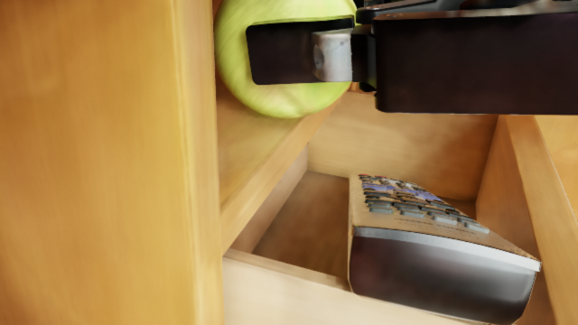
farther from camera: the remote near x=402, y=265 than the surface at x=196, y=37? yep
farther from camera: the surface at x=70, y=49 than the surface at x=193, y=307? nope
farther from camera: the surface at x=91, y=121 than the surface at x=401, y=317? nope
